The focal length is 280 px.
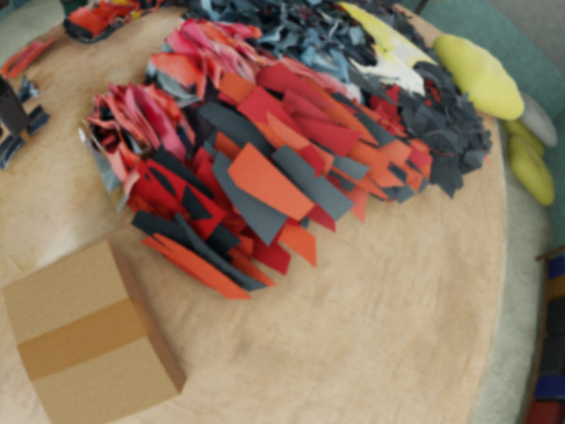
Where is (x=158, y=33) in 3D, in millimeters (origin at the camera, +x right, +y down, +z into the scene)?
(-335, -477, 588)

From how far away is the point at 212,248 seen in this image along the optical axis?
14.18 inches

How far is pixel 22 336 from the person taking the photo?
20.7 centimetres

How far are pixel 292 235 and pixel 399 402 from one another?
1.178 feet

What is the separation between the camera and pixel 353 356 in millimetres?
400

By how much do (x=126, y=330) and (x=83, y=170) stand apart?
1.030 feet

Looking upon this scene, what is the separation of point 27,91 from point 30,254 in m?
0.419

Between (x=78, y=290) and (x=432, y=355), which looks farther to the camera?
(x=432, y=355)

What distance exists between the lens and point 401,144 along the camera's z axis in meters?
0.499

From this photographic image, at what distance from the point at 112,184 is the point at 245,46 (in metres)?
0.340

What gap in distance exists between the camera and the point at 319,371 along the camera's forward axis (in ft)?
1.244

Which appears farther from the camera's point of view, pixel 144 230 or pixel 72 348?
pixel 144 230

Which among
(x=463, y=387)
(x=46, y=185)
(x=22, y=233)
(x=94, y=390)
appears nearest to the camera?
(x=94, y=390)

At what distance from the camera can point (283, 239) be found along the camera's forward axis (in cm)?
38.6

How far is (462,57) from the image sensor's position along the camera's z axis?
0.709 metres

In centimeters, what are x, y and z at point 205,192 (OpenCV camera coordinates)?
(-10.7, -2.7, 37.6)

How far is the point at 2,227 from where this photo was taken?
31.9 cm

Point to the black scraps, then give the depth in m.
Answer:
(435, 117), 0.590 m

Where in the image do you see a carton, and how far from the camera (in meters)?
(80, 311), 0.246 meters
